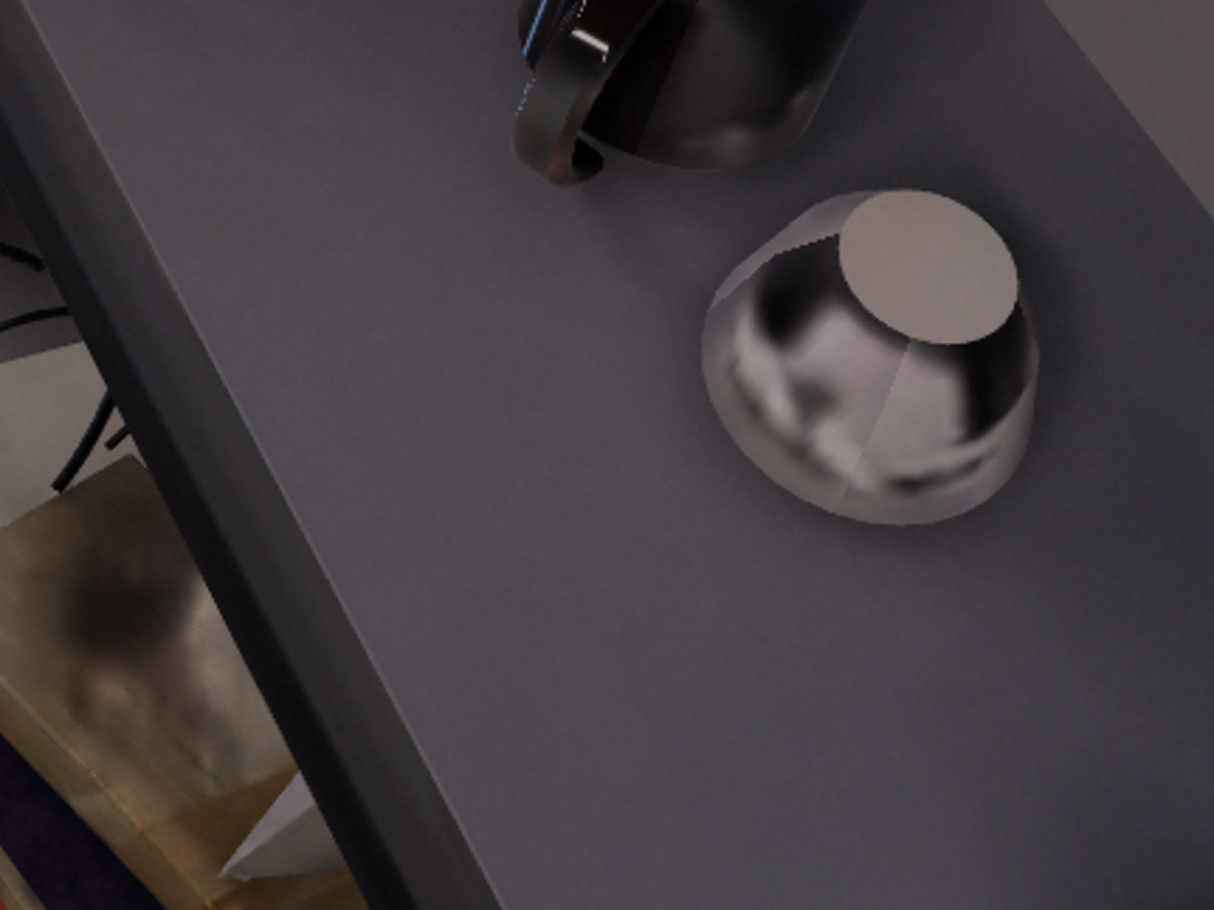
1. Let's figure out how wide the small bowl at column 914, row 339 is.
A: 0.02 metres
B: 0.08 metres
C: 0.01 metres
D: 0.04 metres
B
